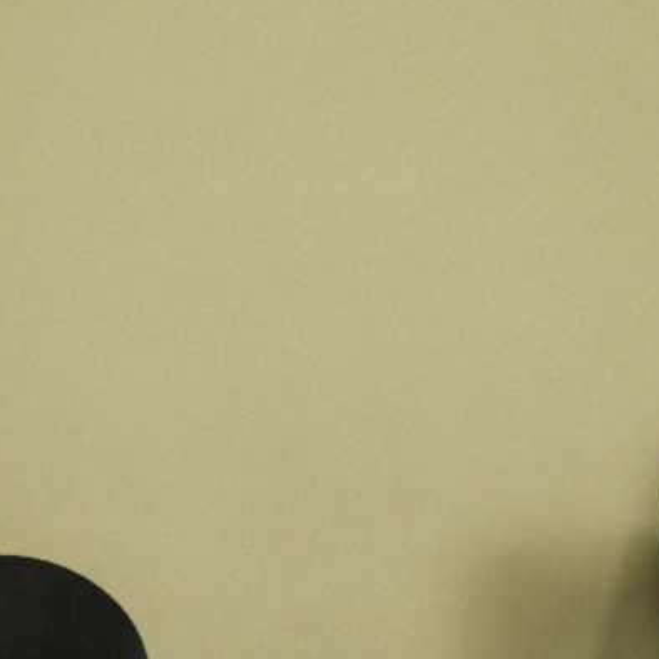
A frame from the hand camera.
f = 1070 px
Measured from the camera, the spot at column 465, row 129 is 15 centimeters away.
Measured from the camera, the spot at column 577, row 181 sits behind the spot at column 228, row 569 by 2 centimeters.
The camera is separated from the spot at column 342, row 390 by 14 centimeters.
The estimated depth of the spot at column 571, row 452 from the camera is 13 centimeters.
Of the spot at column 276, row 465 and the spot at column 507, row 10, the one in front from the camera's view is the spot at column 276, row 465.
